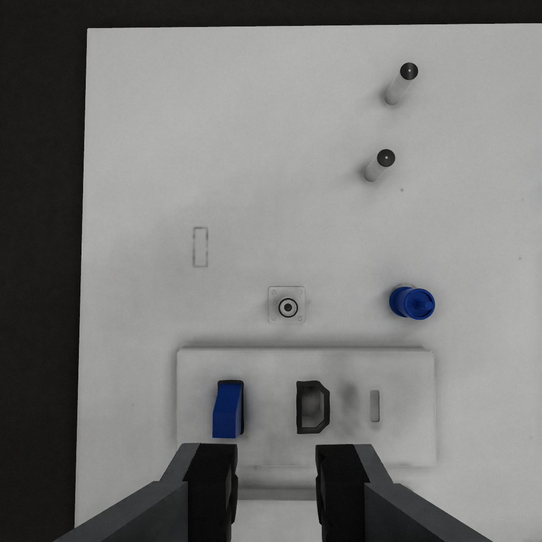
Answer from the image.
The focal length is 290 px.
In the depth comparison of the blue stepped cylinder near x=418, y=305 and the point at x=501, y=8, the closer one is the blue stepped cylinder near x=418, y=305.
From the viewpoint of this photo, the blue tapered block near x=230, y=418 is 11 centimetres away.
From the blue tapered block near x=230, y=418 to the blue stepped cylinder near x=418, y=305 it is 9 centimetres.
The z-distance from the camera to the point at x=433, y=474 is 14 centimetres.
The photo places the point at x=408, y=460 at a depth of 13 centimetres.
Measured in 3D, the distance from the point at x=358, y=396 to the point at x=408, y=460 is 4 centimetres.
From the lens, the point at x=470, y=275 is about 14 centimetres away.
The distance from the camera to the point at x=536, y=302 comes out to 14 centimetres.
